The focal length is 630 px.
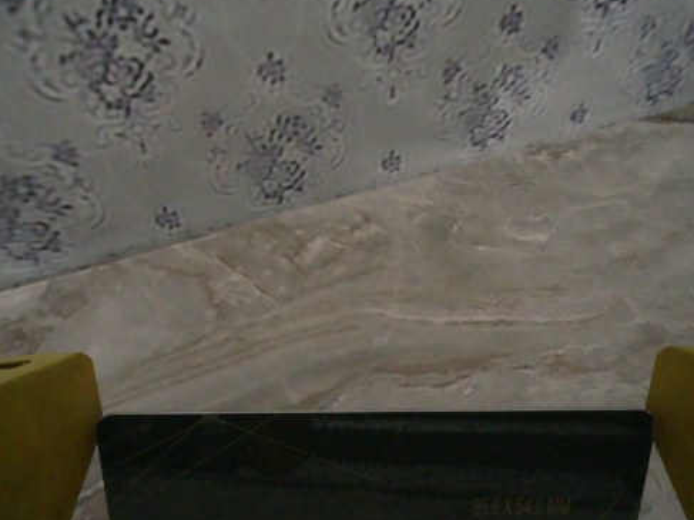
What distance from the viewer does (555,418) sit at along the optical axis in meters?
0.10

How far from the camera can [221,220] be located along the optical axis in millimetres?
309

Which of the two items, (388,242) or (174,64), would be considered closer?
(174,64)

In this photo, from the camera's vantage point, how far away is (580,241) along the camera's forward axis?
304 mm

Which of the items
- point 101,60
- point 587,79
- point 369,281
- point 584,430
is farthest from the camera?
point 587,79

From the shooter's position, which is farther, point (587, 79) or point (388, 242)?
point (587, 79)

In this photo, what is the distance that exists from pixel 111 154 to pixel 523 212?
196 mm

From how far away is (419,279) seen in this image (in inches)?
11.31

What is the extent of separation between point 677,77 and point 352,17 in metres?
0.21

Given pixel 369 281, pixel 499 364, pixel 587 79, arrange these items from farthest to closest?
1. pixel 587 79
2. pixel 369 281
3. pixel 499 364

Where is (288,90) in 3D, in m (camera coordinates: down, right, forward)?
(-0.073, -0.025, 0.273)

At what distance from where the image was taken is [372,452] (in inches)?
3.83

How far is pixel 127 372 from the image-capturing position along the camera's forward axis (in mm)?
253

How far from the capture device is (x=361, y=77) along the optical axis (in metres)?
0.28

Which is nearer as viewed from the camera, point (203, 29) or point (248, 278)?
point (203, 29)

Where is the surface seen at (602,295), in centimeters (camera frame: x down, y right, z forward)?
(1.6, 11.4, 28.1)

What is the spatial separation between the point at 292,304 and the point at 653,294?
161 millimetres

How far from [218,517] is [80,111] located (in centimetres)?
19.3

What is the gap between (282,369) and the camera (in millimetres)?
254

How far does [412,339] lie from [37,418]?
198mm

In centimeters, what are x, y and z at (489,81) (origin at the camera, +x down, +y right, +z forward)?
(-8.8, 7.1, 31.3)

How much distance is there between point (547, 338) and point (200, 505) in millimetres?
197

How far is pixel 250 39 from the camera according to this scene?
0.820ft
